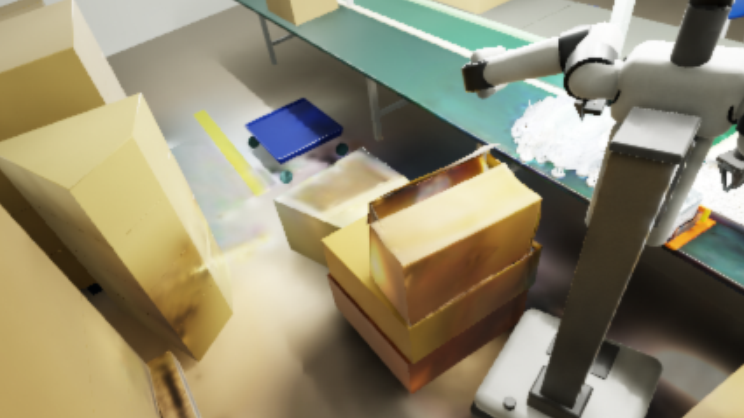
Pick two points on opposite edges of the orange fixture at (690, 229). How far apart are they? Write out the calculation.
Physical size ~ 14.7 cm
Edges: (672, 248), (710, 210)
Size in pixels = sqrt((710 - 672)**2 + (248 - 210)**2) = 54 px
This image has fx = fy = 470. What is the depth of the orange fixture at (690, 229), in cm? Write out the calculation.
Depth = focal length * physical size / size in pixels = 470 * 14.7 / 54 = 127.9 cm
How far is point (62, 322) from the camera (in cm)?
142.4
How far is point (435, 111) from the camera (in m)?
1.894
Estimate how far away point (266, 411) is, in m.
1.956
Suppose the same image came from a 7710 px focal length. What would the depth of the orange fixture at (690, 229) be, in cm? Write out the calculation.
Depth = focal length * physical size / size in pixels = 7710 * 14.7 / 54 = 2098.8 cm
